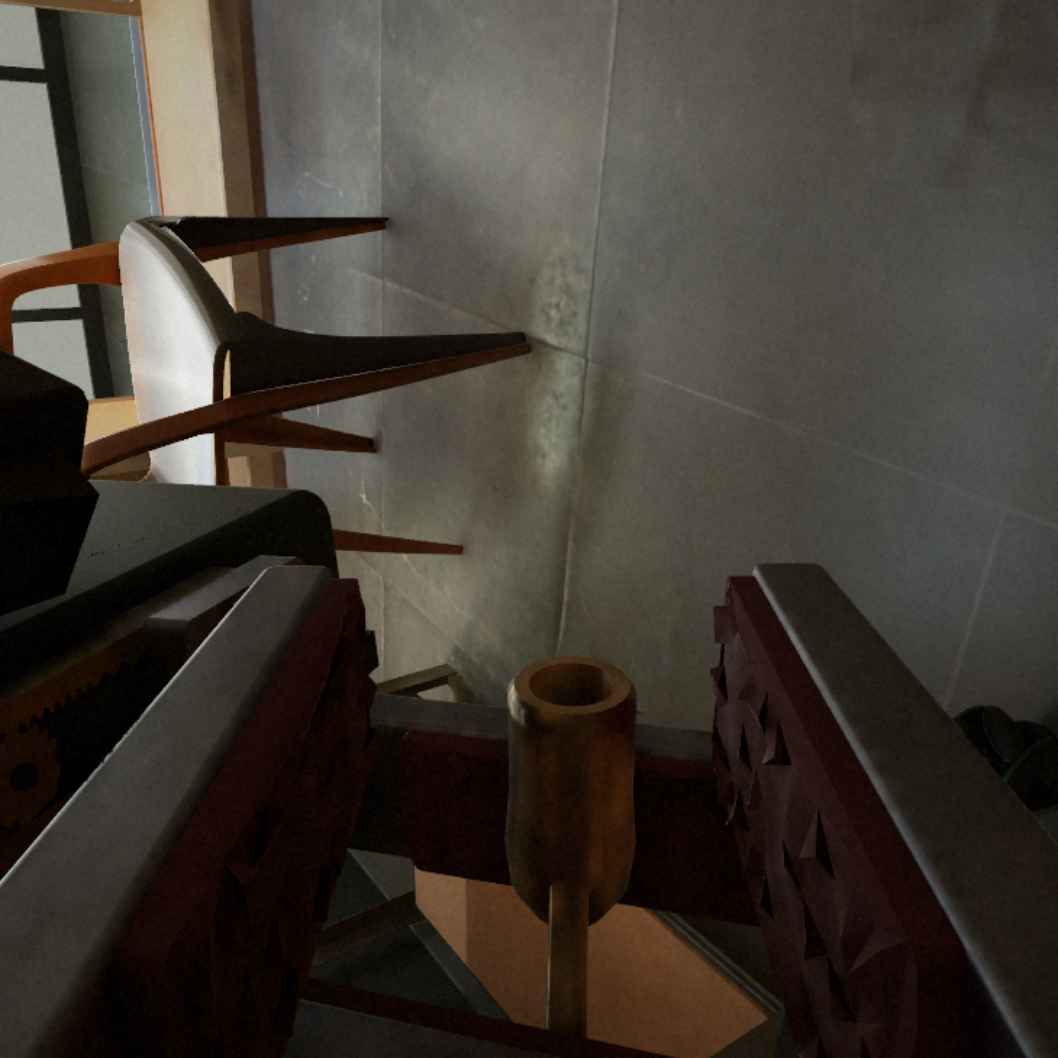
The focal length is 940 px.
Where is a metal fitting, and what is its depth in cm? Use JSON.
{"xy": [577, 835], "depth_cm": 7.0}
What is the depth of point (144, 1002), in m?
0.036
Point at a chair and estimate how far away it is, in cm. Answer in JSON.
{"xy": [170, 254], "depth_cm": 122.2}
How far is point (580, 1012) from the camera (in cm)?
6.9
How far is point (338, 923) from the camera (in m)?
1.712
